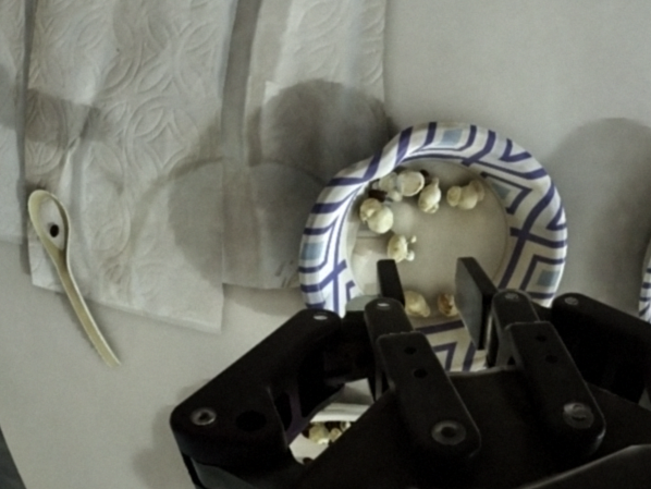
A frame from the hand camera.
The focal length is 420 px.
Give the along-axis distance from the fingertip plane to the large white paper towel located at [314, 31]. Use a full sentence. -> Along the gripper's pointing direction, the large white paper towel located at [314, 31] lies ahead of the fingertips by 8.2 cm.
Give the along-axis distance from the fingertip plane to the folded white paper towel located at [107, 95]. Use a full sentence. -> Along the gripper's pointing direction, the folded white paper towel located at [107, 95] lies ahead of the fingertips by 8.1 cm.
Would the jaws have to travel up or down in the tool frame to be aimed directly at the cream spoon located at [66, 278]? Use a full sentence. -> For pointing at the cream spoon located at [66, 278], the required vertical shift in the end effector's frame is down.
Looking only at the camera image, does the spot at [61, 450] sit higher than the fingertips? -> No.
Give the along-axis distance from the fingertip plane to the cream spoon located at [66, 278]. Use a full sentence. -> Along the gripper's pointing direction, the cream spoon located at [66, 278] lies ahead of the fingertips by 7.1 cm.
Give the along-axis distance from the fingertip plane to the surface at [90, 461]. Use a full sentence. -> Along the gripper's pointing direction, the surface at [90, 461] lies ahead of the fingertips by 8.0 cm.
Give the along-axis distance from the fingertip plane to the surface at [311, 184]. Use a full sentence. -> Along the gripper's pointing direction, the surface at [311, 184] lies ahead of the fingertips by 8.2 cm.
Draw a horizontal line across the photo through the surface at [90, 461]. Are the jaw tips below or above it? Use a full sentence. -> In the photo, the jaw tips are above the surface at [90, 461].
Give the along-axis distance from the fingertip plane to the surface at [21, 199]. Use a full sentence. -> Along the gripper's pointing direction, the surface at [21, 199] lies ahead of the fingertips by 8.2 cm.
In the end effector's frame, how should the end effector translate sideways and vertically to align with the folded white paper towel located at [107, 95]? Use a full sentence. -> To line the gripper up with the folded white paper towel located at [107, 95] in its own frame, it should move 18.0 cm left and 8.2 cm up.
